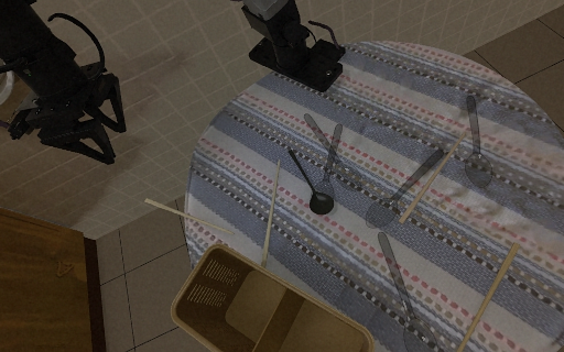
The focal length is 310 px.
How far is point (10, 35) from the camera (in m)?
0.298
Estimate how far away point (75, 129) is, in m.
0.356
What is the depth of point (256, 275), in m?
0.469
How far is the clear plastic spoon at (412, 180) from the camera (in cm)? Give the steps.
True span: about 17.6 cm
Opposite edges: (367, 226), (442, 151)
Span in the image = sqrt((442 - 367)^2 + (226 - 151)^2) = 106 px
Distance from the camera = focal length * true span / span in the image = 310 * 17.6 / 106 = 51.5 cm
